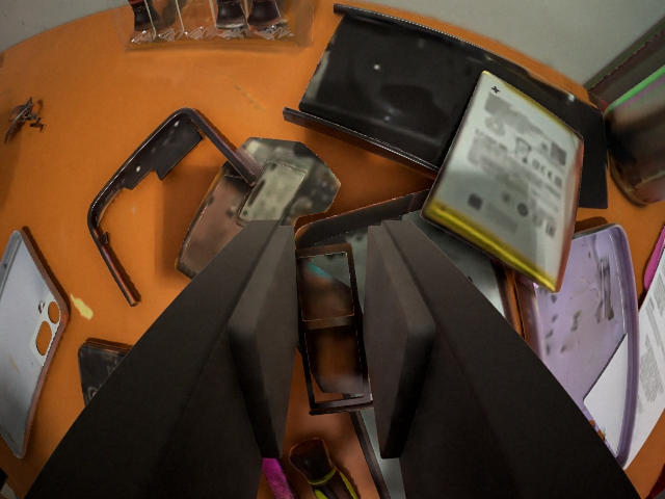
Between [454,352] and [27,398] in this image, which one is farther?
[27,398]

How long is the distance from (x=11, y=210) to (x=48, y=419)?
14.3 centimetres

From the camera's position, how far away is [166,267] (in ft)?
0.393

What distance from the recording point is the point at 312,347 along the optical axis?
0.069m

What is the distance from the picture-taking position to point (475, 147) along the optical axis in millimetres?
113

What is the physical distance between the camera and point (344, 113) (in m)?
0.124

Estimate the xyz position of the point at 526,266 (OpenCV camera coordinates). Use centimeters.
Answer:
(7.7, 0.7, 10.2)

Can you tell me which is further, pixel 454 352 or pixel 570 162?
pixel 570 162

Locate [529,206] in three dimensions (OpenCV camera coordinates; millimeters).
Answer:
(83, -18, 107)

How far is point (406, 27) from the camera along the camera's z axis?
13.0 centimetres

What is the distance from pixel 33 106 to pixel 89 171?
102 mm

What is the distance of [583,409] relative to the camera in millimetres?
112

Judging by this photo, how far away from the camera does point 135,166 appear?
121 mm

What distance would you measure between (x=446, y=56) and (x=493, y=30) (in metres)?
0.053

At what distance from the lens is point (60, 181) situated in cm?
12.4

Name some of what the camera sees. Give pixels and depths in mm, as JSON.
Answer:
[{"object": "sim tray", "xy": [325, 346], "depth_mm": 69}]

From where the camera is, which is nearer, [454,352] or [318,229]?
[454,352]

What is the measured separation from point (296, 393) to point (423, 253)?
97 mm
